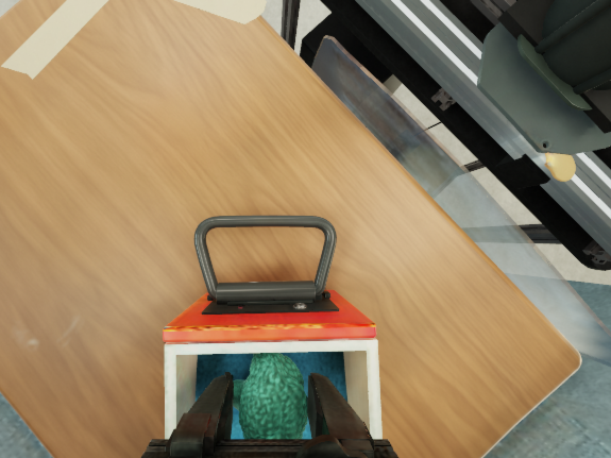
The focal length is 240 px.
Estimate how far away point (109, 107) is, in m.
0.225
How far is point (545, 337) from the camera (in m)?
0.216
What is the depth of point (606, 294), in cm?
26.5
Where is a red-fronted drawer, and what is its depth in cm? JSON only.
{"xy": [328, 329], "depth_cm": 13.1}
